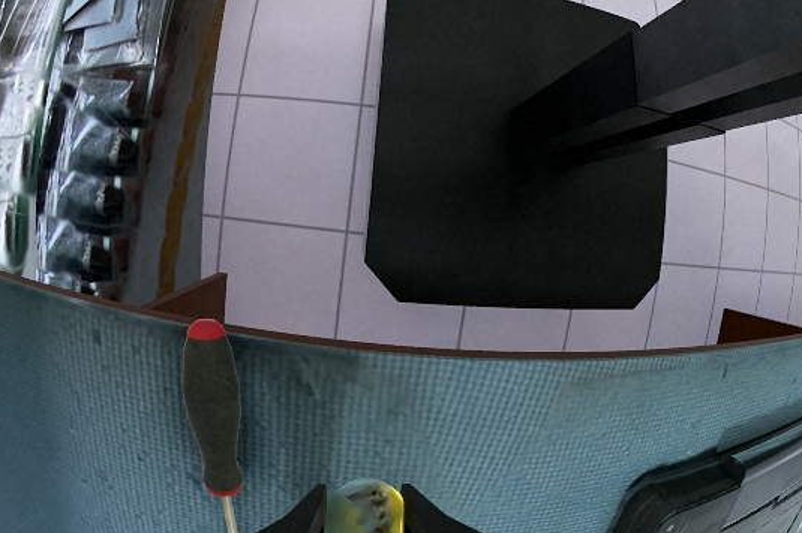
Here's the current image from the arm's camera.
Input: Gripper-to-black laptop seen at (669, 527) alignment offset, please. Answer in a sentence.
Output: Adjust 169 mm right and 78 mm down.
Input: Shift needed to aim at the black laptop battery, excluding any forward motion? Answer in a sentence.
Output: It needs 235 mm right and 64 mm down.
Input: In this picture, how far from the camera is the black laptop battery? Tell me briefly.
Output: Close to 135 mm.
